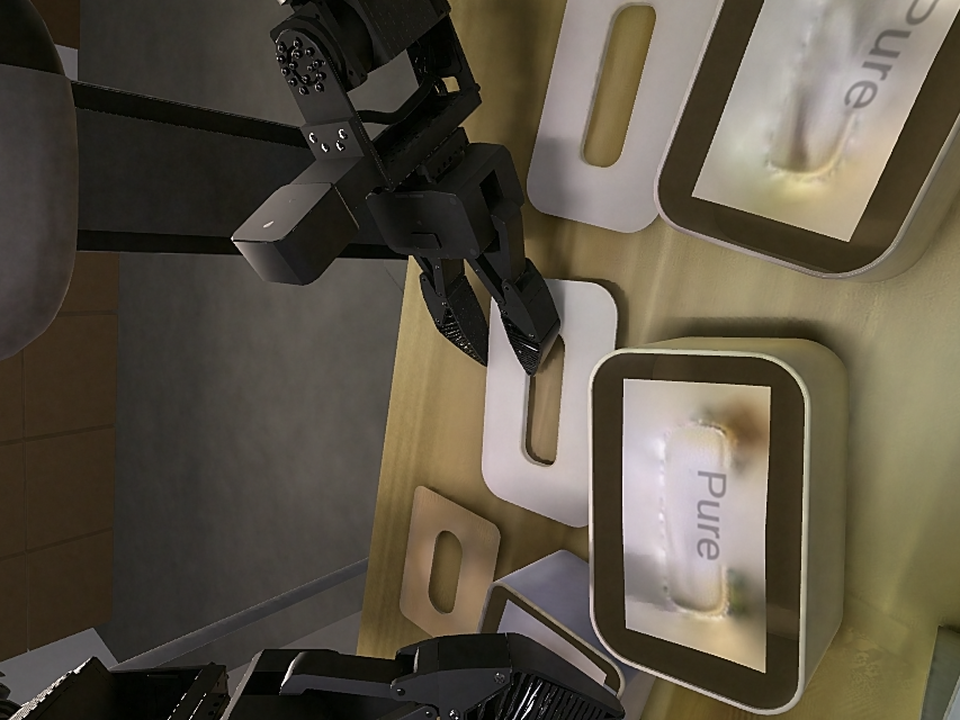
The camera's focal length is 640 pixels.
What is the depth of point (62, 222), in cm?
35.7
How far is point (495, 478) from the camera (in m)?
0.504
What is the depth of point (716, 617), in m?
0.333
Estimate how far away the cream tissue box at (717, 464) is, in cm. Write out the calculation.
Physical size ≈ 18.8 cm
Endpoints: (714, 698), (719, 337)
Apparent size = sqrt((719 - 714)^2 + (698 - 337)^2) = 361 px
Depth = focal length * physical size / apparent size = 640 * 18.8 / 361 = 33.3 cm
